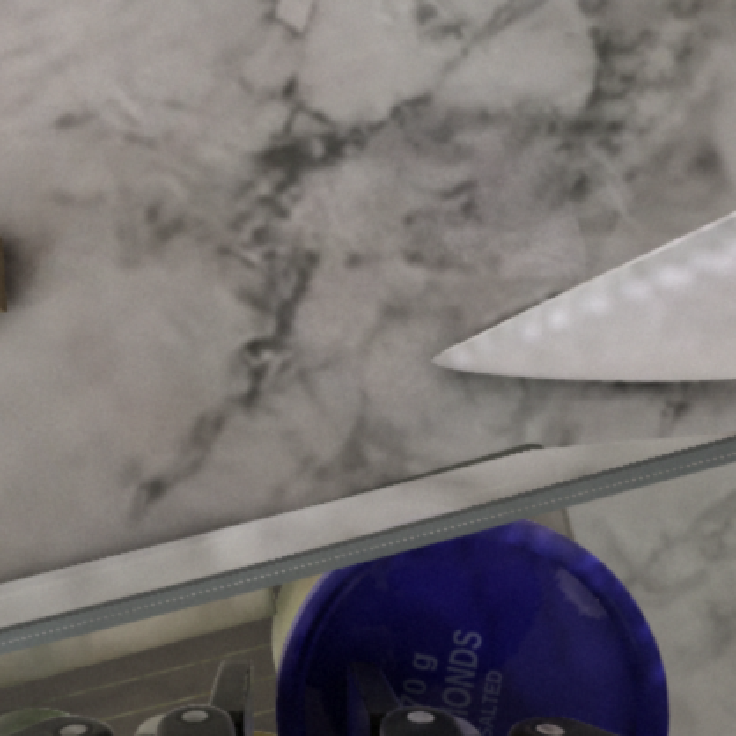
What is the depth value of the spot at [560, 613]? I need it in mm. 169
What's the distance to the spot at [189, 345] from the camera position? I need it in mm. 231
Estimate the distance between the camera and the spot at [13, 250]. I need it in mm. 225
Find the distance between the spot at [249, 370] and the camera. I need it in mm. 233
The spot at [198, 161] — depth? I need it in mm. 239
